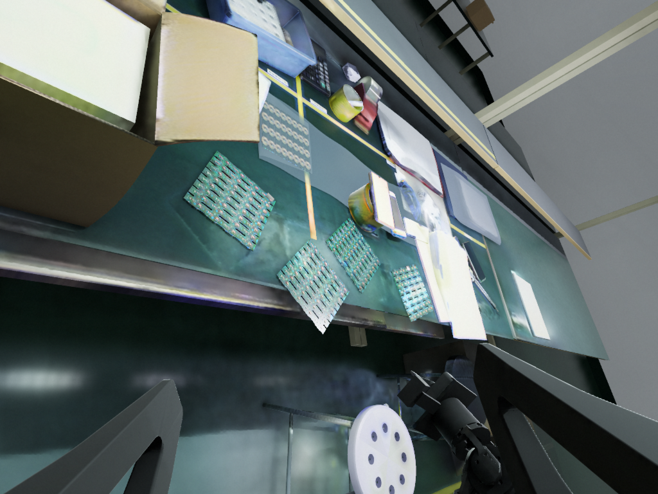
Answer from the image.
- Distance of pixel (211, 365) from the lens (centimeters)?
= 133.2
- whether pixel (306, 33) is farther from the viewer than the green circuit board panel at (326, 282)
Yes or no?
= yes
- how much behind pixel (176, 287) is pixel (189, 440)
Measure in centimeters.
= 61.5
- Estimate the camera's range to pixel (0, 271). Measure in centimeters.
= 43.2
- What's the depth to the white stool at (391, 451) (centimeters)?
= 120.1
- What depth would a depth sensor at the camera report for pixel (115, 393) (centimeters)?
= 108.7
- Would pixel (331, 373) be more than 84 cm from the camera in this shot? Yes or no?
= yes
